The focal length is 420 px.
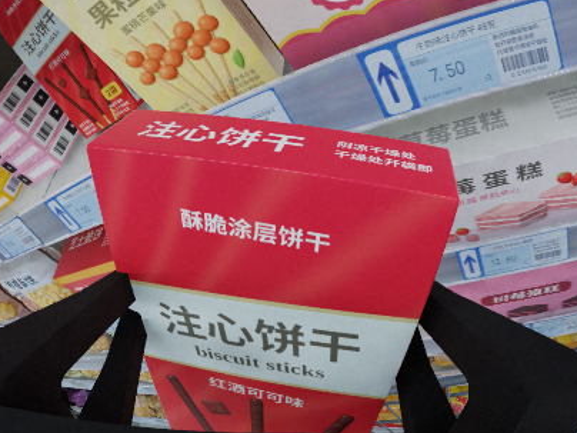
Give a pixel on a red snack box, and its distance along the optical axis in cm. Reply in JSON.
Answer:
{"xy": [287, 216], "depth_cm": 8.5}

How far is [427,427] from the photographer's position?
0.10 m

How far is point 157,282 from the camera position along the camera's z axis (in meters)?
0.11

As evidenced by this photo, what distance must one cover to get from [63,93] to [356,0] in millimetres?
279

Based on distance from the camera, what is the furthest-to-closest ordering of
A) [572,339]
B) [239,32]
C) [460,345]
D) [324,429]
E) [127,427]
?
[572,339] → [239,32] → [324,429] → [460,345] → [127,427]

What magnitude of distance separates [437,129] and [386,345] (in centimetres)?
21.5

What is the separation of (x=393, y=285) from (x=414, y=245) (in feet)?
0.04

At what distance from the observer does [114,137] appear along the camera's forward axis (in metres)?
0.09

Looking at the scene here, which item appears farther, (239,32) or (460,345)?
(239,32)

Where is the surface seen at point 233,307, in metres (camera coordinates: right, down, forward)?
(-0.014, 0.023, 0.104)

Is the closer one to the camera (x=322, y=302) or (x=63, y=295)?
(x=322, y=302)

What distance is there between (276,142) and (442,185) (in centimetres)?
3.5

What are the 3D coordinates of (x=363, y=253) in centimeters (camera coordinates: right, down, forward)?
(1.5, 0.8, 8.5)

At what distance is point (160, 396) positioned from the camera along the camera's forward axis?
14.5 centimetres

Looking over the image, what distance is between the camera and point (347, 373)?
10.9cm

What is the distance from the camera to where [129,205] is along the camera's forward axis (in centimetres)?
9.3

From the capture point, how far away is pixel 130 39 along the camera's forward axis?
21.1 cm

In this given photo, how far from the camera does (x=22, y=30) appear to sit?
28.7cm
